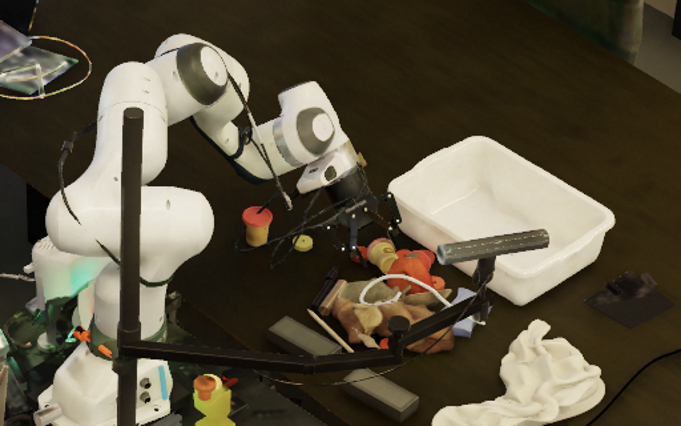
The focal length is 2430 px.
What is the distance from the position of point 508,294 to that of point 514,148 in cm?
49.8

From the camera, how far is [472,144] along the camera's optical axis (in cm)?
461.8

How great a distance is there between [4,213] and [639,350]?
194.7 cm

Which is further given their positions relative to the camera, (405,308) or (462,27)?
(462,27)

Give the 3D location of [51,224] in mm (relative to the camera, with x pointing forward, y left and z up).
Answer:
(3699, 440, -17)

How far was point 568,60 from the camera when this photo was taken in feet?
16.568

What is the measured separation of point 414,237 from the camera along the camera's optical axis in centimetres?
450.7

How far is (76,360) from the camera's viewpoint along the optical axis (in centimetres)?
385.1

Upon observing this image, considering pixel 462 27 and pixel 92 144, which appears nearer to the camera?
pixel 92 144

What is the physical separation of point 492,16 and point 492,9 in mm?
26

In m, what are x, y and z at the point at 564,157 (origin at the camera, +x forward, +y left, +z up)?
(4.773, -0.440, 0.108)

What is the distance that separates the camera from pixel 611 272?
14.736 ft

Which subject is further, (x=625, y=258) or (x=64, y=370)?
(x=625, y=258)

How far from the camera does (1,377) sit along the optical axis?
349.4 cm

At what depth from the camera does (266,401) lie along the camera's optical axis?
4004 millimetres

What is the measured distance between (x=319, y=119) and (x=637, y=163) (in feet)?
2.578

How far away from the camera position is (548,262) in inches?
170.41
